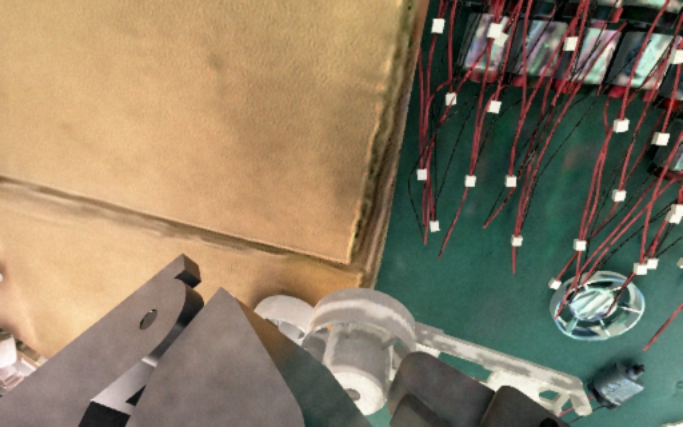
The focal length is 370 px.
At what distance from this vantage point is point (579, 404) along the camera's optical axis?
0.382ft

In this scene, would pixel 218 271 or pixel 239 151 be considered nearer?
pixel 239 151

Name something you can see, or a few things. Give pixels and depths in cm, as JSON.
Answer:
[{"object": "grey motor", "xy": [622, 390], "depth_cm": 19.7}]

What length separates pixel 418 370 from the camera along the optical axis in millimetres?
103

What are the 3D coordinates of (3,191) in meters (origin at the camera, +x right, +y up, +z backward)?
(-0.178, 0.012, -0.196)

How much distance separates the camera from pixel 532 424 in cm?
9.0

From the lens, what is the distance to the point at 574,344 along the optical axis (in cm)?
20.2

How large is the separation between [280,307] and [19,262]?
165 mm

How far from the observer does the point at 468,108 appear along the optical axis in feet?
0.498

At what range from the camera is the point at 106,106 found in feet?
0.526

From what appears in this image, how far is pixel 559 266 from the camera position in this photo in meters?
0.181

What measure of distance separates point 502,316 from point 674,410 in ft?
0.406

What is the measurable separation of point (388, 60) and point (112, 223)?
0.516 ft

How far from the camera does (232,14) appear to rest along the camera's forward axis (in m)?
0.130

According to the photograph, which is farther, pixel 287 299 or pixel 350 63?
pixel 287 299

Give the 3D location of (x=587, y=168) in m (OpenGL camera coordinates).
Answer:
(0.104, 0.019, -0.157)

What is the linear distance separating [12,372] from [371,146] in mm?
301

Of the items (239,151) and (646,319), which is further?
(646,319)
